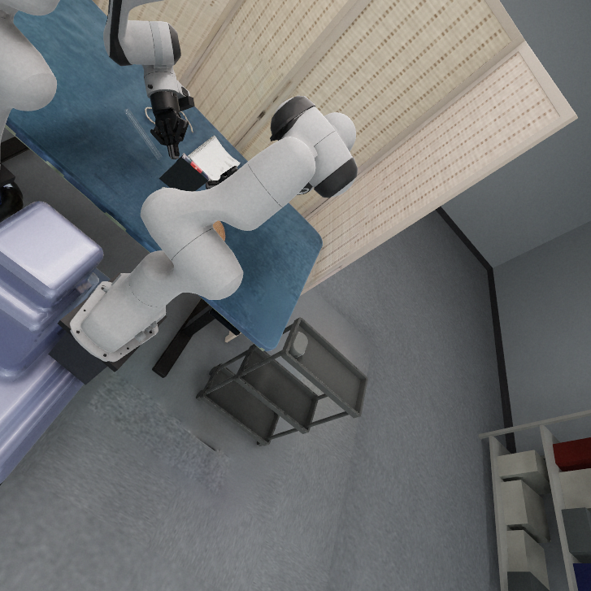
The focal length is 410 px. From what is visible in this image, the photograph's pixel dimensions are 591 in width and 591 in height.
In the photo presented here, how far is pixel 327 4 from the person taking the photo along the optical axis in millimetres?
1461

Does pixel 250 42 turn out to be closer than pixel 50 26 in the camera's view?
No

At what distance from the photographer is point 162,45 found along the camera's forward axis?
39.76 inches

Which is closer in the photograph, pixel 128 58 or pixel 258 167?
pixel 258 167

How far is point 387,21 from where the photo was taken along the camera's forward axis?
1.415 m

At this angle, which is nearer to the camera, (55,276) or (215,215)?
(215,215)

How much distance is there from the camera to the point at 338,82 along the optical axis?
158.4cm

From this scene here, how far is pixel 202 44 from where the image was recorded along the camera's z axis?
1.864 metres

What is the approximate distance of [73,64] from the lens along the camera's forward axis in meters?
1.293

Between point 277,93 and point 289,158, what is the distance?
3.529 ft

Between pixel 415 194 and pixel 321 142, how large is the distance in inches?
30.91

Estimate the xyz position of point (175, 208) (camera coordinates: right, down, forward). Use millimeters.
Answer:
(-229, -167, 774)

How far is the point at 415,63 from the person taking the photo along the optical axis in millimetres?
1498

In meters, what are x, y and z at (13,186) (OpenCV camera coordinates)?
(-0.849, -0.327, 1.208)

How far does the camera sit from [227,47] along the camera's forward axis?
1.808 m

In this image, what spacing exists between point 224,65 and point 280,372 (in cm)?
142.1

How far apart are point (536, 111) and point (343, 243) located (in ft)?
2.584
